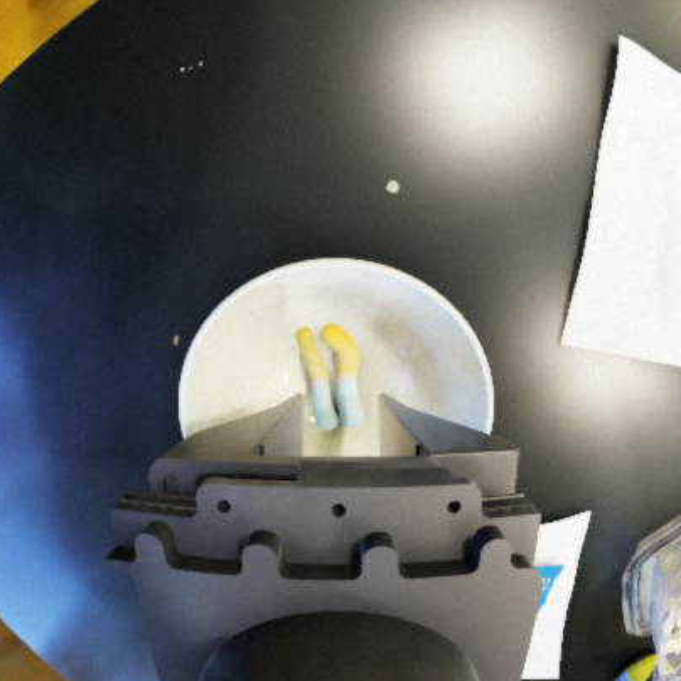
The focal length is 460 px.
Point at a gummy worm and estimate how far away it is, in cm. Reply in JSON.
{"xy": [317, 375], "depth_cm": 20.3}
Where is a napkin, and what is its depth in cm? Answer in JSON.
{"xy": [653, 231], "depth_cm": 20.4}
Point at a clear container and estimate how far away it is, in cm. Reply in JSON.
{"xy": [641, 565], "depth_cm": 24.6}
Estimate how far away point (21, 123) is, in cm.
19.0
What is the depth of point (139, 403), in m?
0.225
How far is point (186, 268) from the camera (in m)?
0.209
